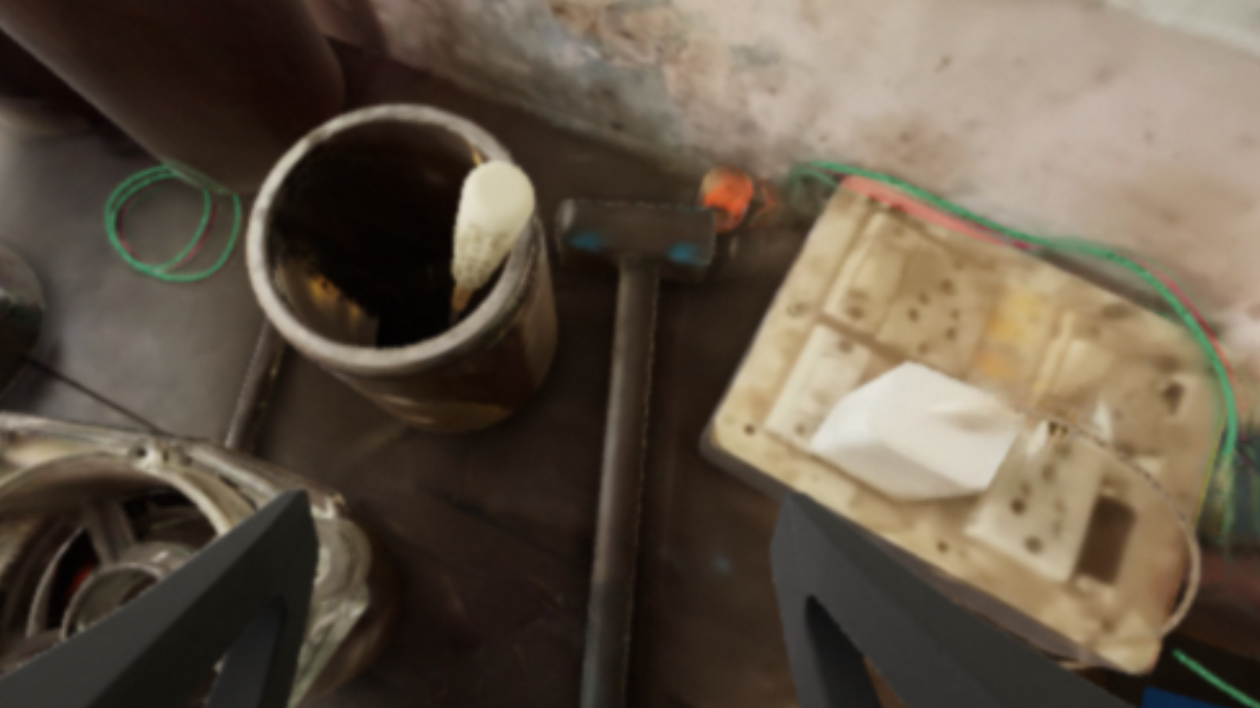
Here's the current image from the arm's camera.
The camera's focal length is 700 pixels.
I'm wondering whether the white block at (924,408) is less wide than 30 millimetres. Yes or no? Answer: no
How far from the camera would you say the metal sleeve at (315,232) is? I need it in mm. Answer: The distance from the camera to the metal sleeve at (315,232) comes out to 316 millimetres.
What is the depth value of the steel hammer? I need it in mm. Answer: The steel hammer is at a depth of 381 millimetres.
